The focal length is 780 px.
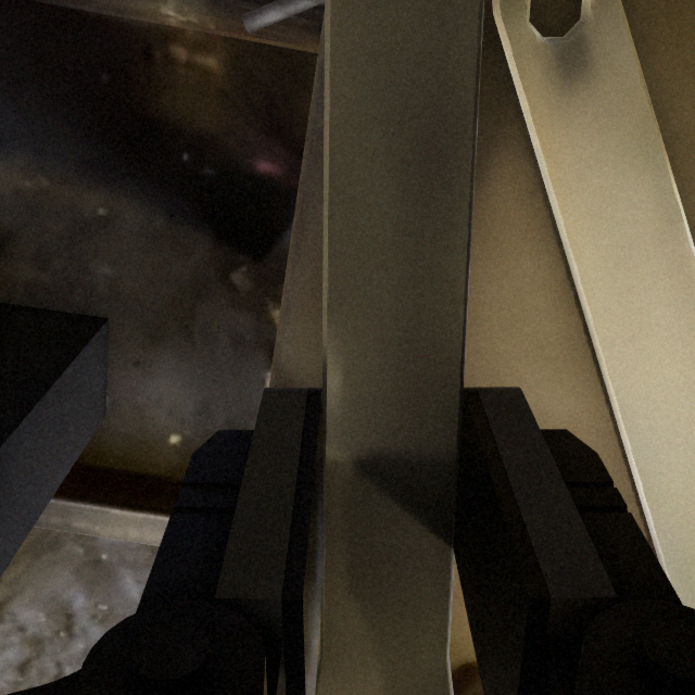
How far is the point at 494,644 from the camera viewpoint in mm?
71

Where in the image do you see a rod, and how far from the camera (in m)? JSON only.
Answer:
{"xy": [264, 20], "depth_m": 0.649}

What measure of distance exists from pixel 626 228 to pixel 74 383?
826 mm

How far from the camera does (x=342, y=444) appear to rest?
0.090 m

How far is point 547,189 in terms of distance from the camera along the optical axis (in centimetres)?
10.9

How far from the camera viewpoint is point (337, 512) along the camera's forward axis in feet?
0.309

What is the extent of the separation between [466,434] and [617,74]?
0.172ft

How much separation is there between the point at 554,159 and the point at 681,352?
37 millimetres

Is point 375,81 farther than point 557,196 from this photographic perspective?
No

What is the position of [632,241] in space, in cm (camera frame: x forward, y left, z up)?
(11.1, -4.1, 1.5)

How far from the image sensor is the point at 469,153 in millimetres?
77

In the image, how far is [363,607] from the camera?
3.96 inches

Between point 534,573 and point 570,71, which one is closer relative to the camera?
point 534,573

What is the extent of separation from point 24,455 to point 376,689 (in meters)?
0.707

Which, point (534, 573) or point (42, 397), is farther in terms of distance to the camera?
point (42, 397)

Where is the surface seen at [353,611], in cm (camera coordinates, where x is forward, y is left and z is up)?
(10.1, -0.1, -3.4)

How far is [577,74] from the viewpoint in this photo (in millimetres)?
101

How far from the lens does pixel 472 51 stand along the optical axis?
0.073 m
